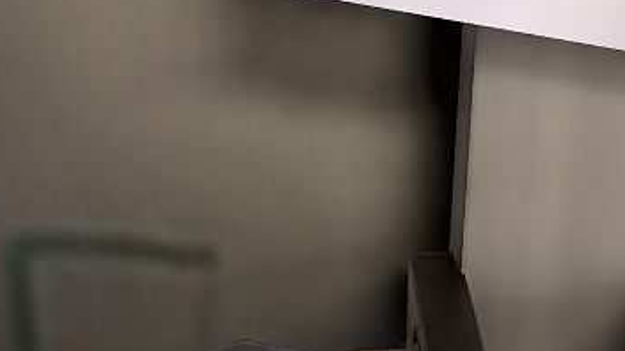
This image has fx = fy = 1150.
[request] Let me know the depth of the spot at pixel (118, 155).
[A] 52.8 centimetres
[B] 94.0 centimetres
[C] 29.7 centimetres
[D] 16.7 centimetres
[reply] D
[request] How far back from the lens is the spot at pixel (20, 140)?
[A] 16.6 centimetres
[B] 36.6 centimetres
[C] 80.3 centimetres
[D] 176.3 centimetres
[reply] A
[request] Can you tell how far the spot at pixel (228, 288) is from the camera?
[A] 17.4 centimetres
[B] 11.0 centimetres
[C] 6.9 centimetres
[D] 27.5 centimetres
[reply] A
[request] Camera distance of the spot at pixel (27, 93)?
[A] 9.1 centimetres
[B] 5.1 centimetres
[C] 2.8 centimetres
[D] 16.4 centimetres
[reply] D
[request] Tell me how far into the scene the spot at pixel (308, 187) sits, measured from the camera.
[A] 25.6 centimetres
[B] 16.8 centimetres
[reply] B
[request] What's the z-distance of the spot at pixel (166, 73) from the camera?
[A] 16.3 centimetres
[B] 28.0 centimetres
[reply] A
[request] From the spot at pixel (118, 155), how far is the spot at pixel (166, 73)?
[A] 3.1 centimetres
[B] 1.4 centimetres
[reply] B
